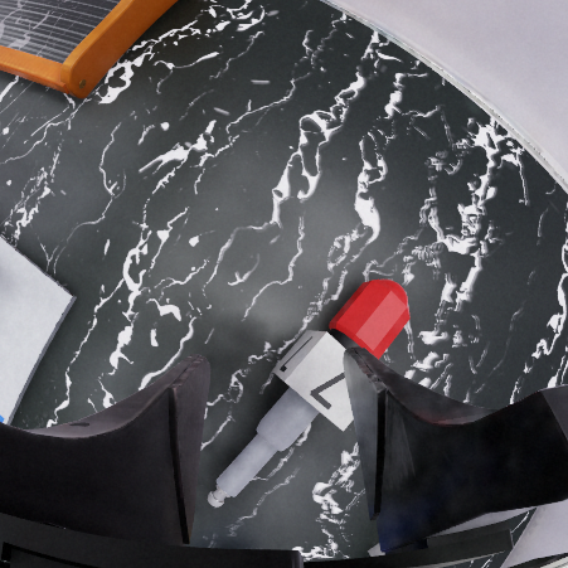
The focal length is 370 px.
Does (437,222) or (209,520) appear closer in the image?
(209,520)

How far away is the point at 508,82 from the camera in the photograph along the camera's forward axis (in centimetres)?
29.2

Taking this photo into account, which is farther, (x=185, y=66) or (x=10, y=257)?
(x=185, y=66)

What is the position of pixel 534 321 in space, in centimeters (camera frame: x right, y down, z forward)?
(23.0, 3.0, 28.4)

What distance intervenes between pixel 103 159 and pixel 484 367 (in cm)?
33.4

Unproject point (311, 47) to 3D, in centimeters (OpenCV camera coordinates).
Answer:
(2.2, -20.2, 27.1)

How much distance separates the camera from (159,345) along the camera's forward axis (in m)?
0.23

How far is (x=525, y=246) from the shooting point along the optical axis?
290 millimetres

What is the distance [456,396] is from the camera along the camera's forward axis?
262 mm

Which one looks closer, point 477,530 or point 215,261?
point 477,530

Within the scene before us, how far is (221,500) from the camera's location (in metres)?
0.20

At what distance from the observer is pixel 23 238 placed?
21.7 cm

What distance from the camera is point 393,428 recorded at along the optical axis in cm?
8.7

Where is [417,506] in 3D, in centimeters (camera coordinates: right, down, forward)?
(2.9, 4.9, 6.7)

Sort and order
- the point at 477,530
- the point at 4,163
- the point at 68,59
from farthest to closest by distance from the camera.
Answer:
the point at 4,163, the point at 68,59, the point at 477,530

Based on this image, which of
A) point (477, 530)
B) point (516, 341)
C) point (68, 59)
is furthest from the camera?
point (516, 341)

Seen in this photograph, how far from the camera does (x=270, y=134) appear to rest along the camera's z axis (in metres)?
0.26

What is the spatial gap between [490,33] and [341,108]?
174 mm

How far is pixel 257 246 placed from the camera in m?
0.25

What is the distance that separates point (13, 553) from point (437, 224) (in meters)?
0.30

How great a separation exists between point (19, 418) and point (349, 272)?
0.26 m

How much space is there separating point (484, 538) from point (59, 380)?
0.820ft

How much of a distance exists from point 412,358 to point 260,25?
30.0cm
